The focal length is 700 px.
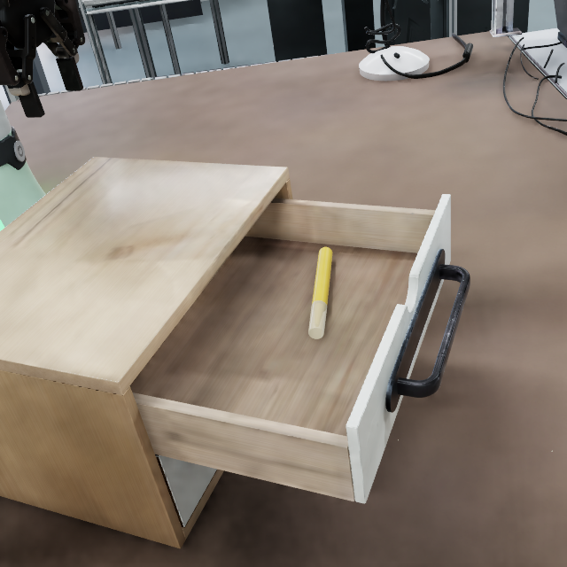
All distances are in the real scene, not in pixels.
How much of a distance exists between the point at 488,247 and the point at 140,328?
55.6 centimetres

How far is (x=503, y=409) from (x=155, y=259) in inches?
14.98

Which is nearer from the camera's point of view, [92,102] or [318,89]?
[318,89]

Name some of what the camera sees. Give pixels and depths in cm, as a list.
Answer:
- yellow felt pen (318, 291): 68.4 cm
- wooden cabinet (202, 276): 61.3 cm

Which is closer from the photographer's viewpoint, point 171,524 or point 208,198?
point 171,524

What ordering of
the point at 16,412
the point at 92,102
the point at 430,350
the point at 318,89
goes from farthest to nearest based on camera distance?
1. the point at 92,102
2. the point at 318,89
3. the point at 430,350
4. the point at 16,412

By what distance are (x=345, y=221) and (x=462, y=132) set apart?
0.591 m

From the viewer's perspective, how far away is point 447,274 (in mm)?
655

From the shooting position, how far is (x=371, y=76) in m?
1.507

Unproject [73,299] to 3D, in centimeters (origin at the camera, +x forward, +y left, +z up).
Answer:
(61.0, 18.2, -1.4)

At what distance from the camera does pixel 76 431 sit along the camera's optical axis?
0.579 meters

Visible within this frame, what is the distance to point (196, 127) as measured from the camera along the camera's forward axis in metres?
1.434

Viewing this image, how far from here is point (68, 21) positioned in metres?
0.792

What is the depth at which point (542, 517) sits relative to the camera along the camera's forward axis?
2.006ft

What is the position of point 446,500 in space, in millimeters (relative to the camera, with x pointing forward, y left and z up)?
(638, -148, -197)

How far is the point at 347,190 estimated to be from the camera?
1.131 m

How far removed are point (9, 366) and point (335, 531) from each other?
12.38 inches

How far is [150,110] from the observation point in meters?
1.548
